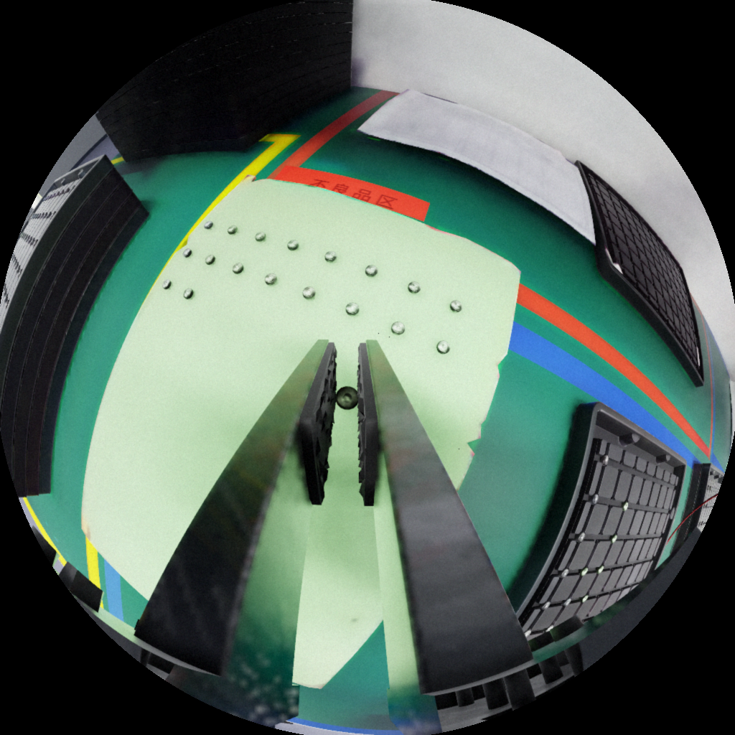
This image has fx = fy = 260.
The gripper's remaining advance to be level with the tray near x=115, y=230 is one hundred ten millimetres.
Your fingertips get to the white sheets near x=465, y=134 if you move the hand one hundred thirty-two millimetres to the right, two hundred twenty-four millimetres up and one hundred eighty-eight millimetres forward.
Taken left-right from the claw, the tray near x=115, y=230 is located two hundred forty-eight millimetres to the left.
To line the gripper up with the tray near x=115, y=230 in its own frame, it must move one hundred seventeen millimetres up.
